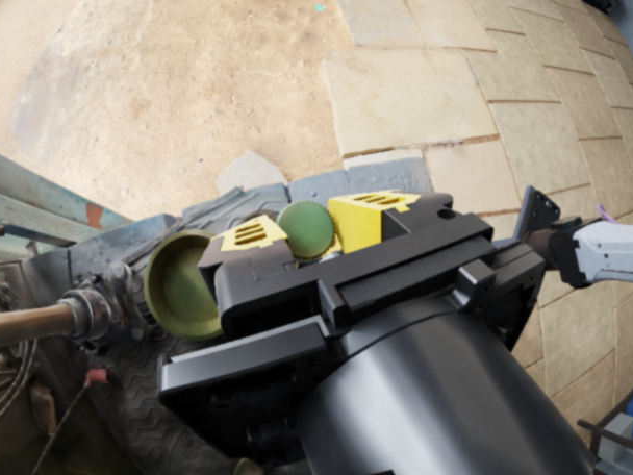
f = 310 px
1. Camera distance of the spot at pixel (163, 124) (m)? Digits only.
1.49
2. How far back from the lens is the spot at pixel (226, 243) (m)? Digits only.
0.10
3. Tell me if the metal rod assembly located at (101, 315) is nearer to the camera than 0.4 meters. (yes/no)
Yes.
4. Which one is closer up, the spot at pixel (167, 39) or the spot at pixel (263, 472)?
spot at pixel (263, 472)
